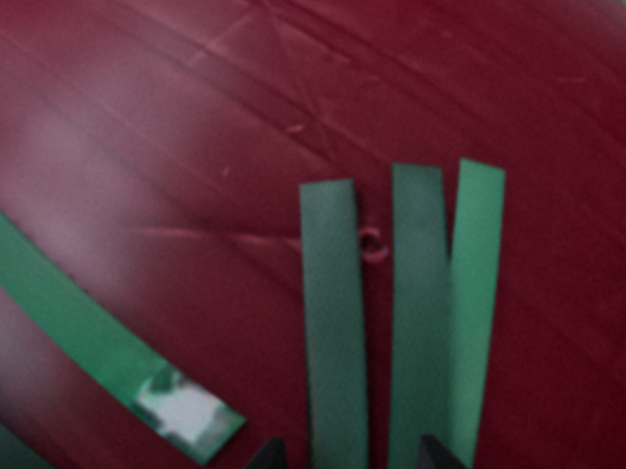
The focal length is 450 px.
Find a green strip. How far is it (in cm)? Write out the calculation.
Pixel: (343, 279)
Edge pixels: (306, 402), (365, 400)
Apparent size = √((365 - 306)² + (402 - 400)²) = 59 px
Physical size ≈ 1.6 cm
Depth = focal length × physical size / apparent size = 450 × 1.6 / 59 = 12.2 cm
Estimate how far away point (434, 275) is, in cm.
12.7
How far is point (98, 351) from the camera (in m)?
0.111
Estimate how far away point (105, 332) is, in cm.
11.2
